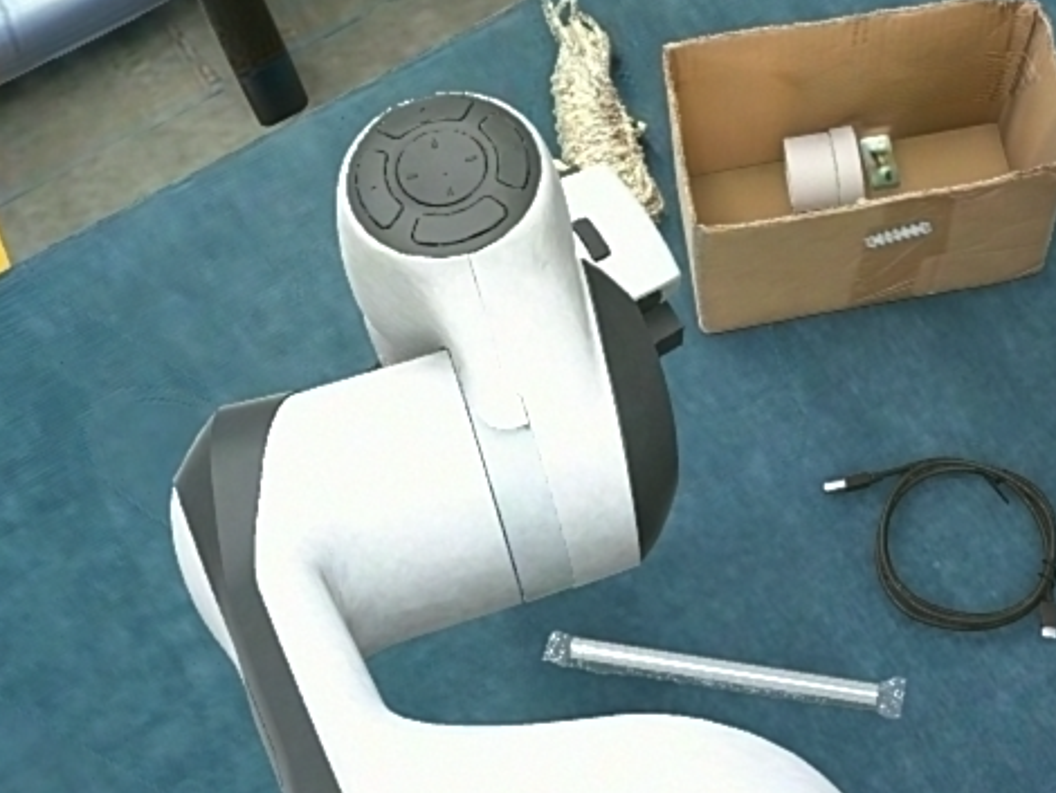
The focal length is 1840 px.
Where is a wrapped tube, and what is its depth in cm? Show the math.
Position in the image: (607, 657)
Endpoints: (548, 644), (903, 698)
Span in pixels = sqrt((903 - 548)^2 + (698 - 644)^2) = 359 px
Actual span ≈ 21.5 cm
Depth = focal length * actual span / span in pixels = 1840 * 21.5 / 359 = 110.2 cm
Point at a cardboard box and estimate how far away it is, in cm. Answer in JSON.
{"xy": [967, 77], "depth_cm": 121.8}
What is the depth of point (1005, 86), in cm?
123.1
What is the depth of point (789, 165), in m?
1.222
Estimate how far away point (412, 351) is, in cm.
69.7
